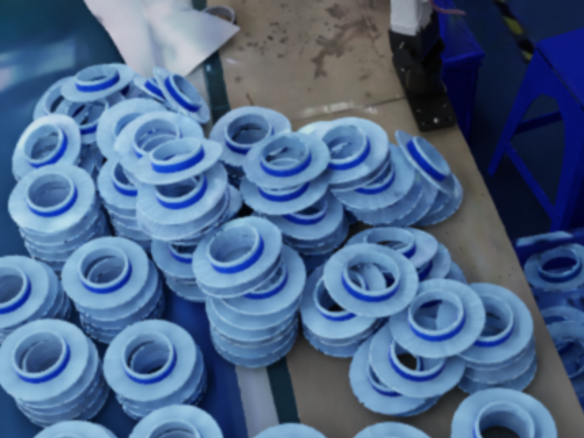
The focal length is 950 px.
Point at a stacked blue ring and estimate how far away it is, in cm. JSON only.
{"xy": [545, 433], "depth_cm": 124.3}
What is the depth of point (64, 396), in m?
1.338
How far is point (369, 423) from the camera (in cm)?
135.2
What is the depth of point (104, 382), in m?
1.398
